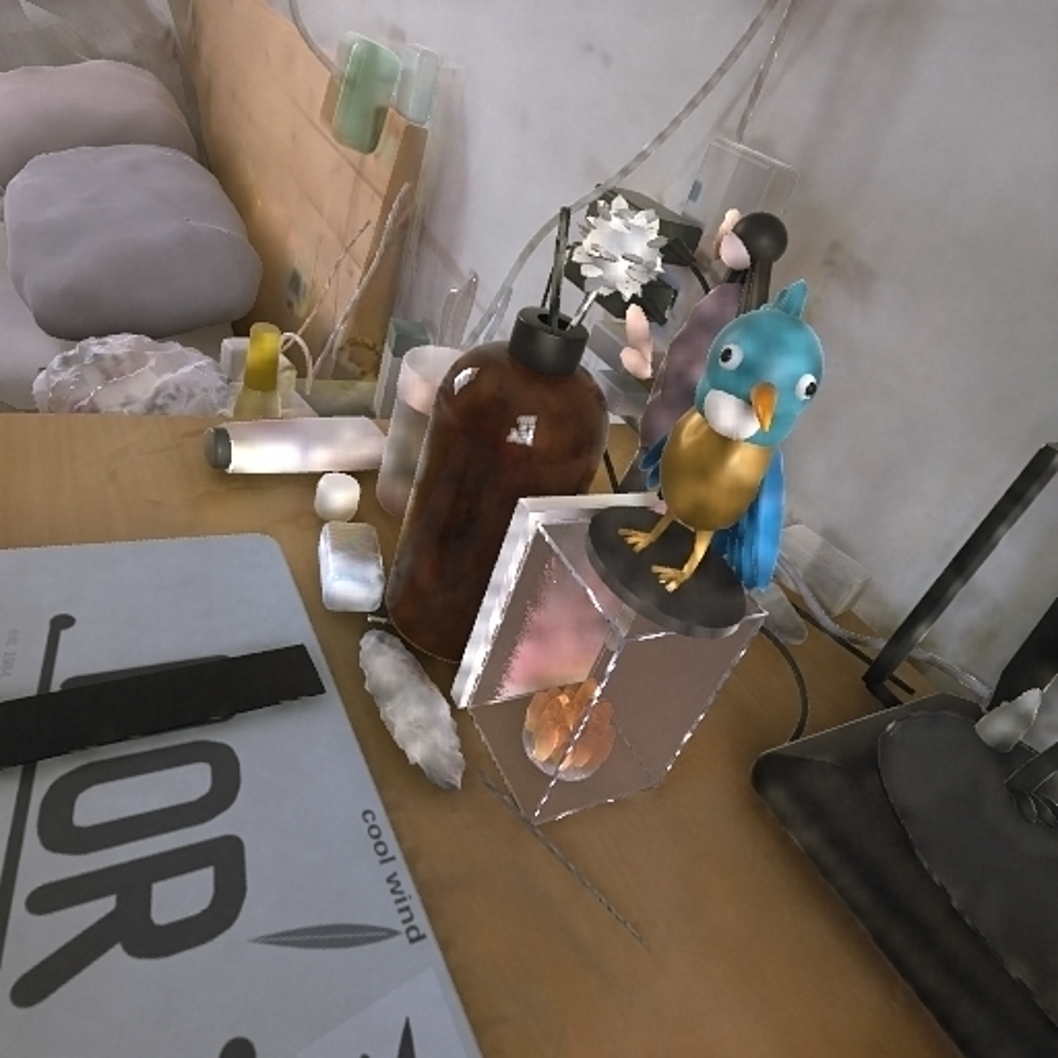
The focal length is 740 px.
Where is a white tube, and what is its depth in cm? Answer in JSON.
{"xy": [304, 449], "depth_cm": 41.1}
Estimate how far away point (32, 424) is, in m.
0.388
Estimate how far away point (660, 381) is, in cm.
40.5
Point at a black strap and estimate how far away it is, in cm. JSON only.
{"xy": [246, 685], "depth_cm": 29.0}
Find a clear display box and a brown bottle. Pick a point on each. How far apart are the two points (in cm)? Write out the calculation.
Clear display box: at (552, 631), depth ≈ 26.1 cm
Brown bottle: at (472, 459), depth ≈ 28.3 cm
Difference in the image plane ≈ 6.9 cm
Depth difference = 28.3 - 26.1 = 2.2 cm
Straight-line distance = √(difference in the image plane² + depth difference²) = √(6.9² + 2.2²) = 7.2 cm
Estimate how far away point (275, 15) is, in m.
1.357
